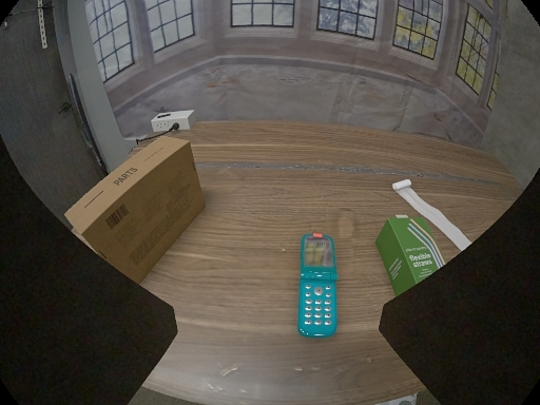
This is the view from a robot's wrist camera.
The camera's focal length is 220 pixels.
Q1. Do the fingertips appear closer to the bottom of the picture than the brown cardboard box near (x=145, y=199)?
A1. yes

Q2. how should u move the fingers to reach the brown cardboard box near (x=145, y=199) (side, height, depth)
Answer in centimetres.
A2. left by 16.9, up by 3.4 and forward by 19.7

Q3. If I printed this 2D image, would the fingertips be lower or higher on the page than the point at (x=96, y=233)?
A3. lower

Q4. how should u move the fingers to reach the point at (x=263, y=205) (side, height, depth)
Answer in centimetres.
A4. left by 1.6, up by 1.8 and forward by 34.5

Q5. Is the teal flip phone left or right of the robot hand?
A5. right

